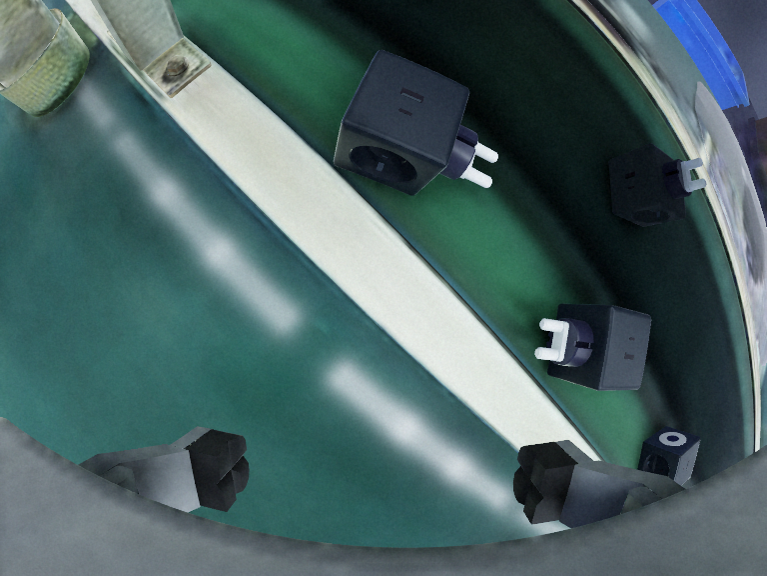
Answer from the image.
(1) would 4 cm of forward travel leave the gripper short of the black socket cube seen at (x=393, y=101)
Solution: yes
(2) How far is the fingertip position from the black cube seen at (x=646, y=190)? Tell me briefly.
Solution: Around 28.7 cm, I'd say.
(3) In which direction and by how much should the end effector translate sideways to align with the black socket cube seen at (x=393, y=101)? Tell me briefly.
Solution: 0.4 cm to the right, roughly.
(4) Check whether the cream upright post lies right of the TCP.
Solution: no
